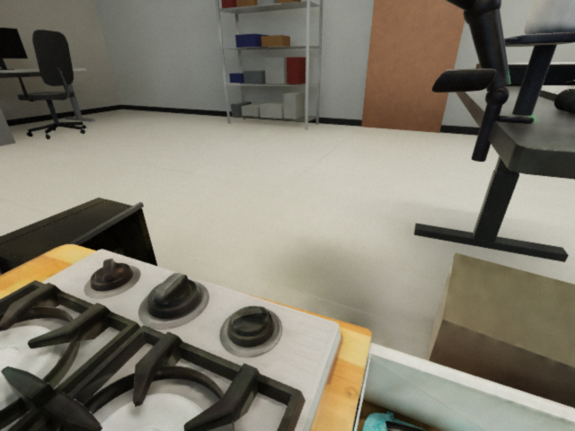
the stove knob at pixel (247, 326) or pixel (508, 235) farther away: pixel (508, 235)
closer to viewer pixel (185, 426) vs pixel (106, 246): pixel (185, 426)
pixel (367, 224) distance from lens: 1.571m
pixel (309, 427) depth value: 0.186m
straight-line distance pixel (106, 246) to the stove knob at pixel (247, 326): 0.929m
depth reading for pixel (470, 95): 0.659m
